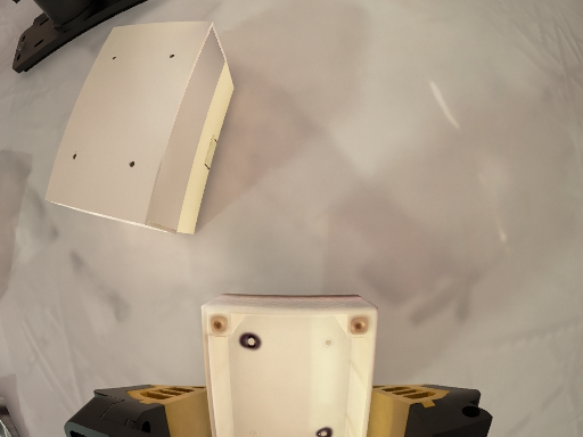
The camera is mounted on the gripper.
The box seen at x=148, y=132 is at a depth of 12 cm.
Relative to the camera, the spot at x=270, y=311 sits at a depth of 11 cm.
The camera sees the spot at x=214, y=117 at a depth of 17 cm.
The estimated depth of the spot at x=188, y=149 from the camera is 14 cm.
